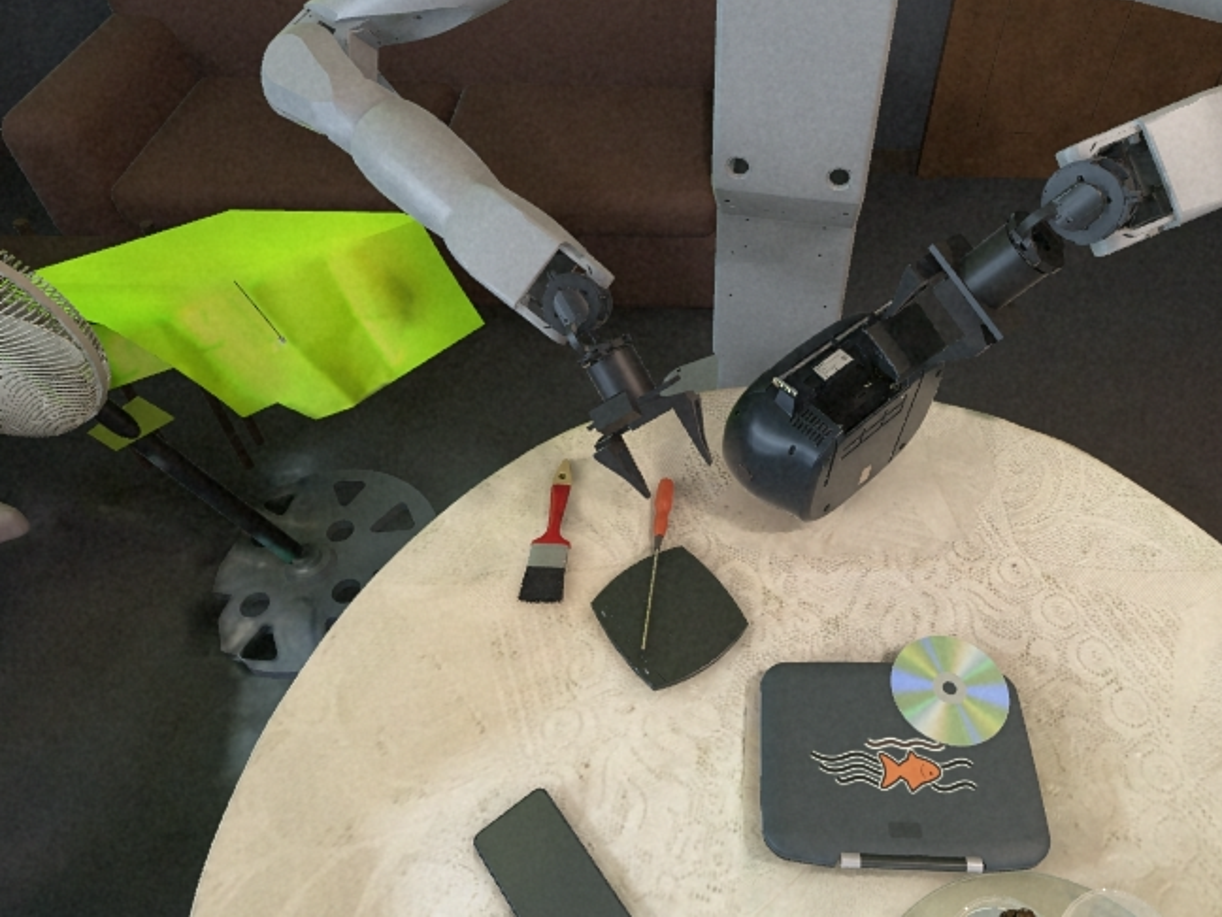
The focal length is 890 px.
Prompt: Camera-to-black phone range? In cm, please. Format: JSON
Response: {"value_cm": 81.3}

Prompt: What's the z-distance of the cd disc from the camera? In cm, please. Format: JSON
Response: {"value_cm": 94.0}

Prompt: Width of the dark flat panel please. In cm, please. Format: JSON
Response: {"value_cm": 14.0}

Prompt: Quick one: the dark flat panel or the dark case, which is farther out from the camera? Format: JSON
Response: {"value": "dark flat panel"}

